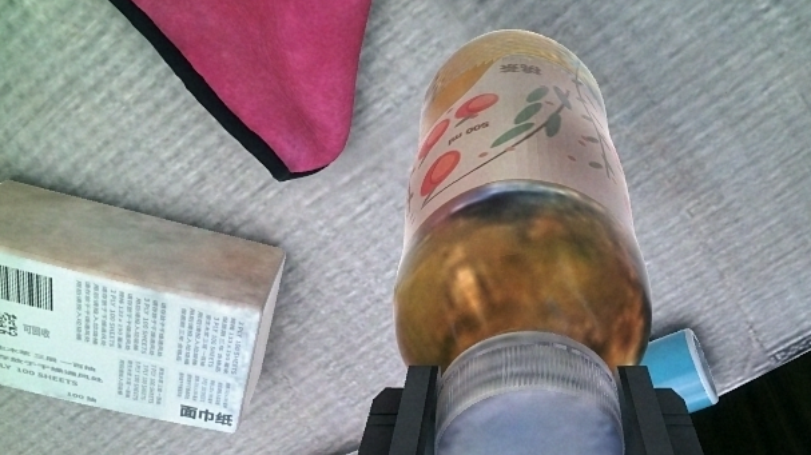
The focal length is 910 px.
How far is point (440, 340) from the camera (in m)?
0.204
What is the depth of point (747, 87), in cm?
41.9
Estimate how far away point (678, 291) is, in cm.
48.4
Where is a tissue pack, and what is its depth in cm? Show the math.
Pixel: (175, 287)
Edge pixels: (100, 406), (145, 214)
Apparent span = sqrt((145 - 100)^2 + (406 - 214)^2) = 197 px
Actual span: about 9.9 cm
Distance = focal length * actual span / apparent span = 910 * 9.9 / 197 = 45.7 cm
